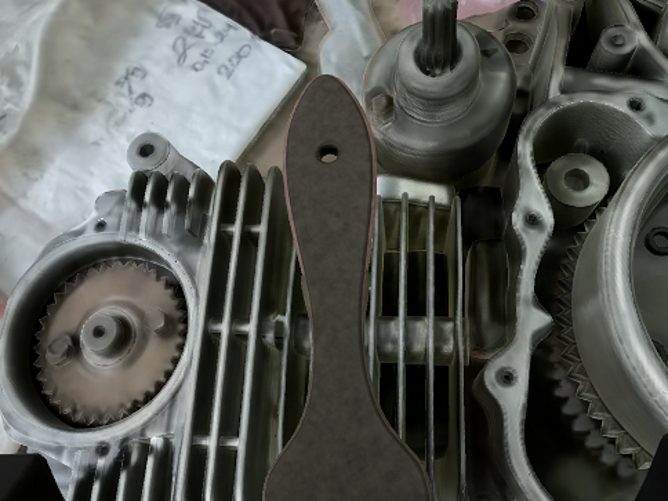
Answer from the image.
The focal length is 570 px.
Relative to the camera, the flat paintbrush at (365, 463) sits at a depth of 5.9 in.
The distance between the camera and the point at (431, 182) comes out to 9.4 in.
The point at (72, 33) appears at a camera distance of 20.8 in.
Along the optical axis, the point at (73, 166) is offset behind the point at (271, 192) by 11.7 in.
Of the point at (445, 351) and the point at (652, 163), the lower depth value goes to the point at (652, 163).
